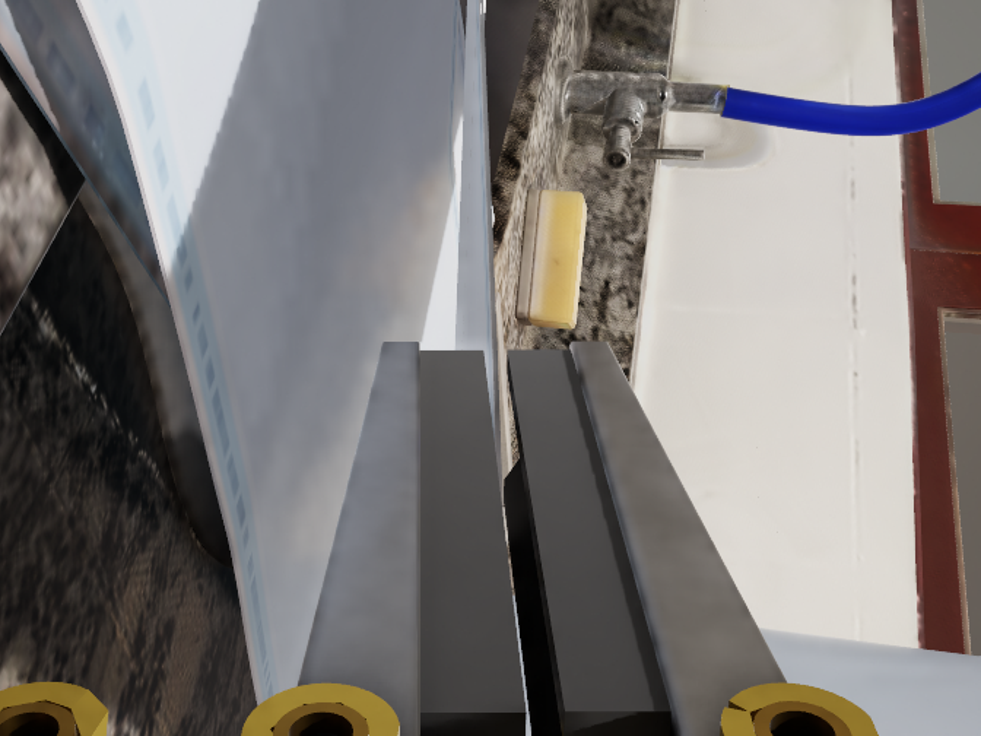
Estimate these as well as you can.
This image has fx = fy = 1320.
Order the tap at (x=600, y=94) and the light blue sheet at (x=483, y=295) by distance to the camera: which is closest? the light blue sheet
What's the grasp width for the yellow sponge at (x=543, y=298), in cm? 3.8 cm
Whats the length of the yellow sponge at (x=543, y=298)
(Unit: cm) 8.2 cm
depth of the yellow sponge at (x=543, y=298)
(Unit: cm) 78.1 cm
